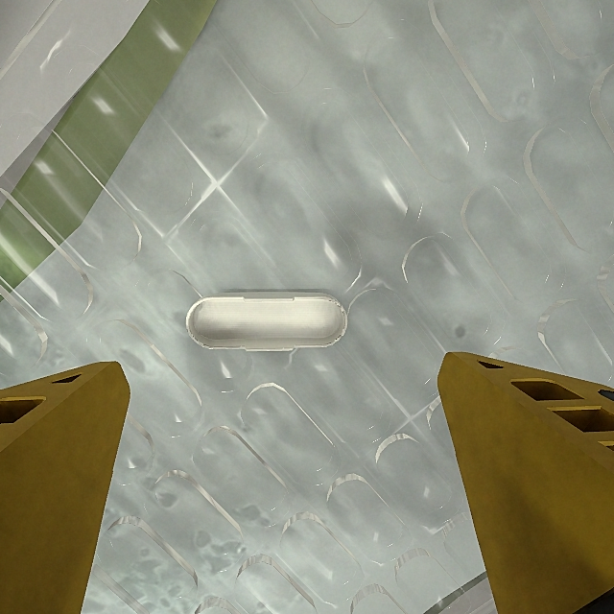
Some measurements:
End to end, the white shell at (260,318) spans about 7.0 centimetres.
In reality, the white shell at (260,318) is 2.6 centimetres wide.
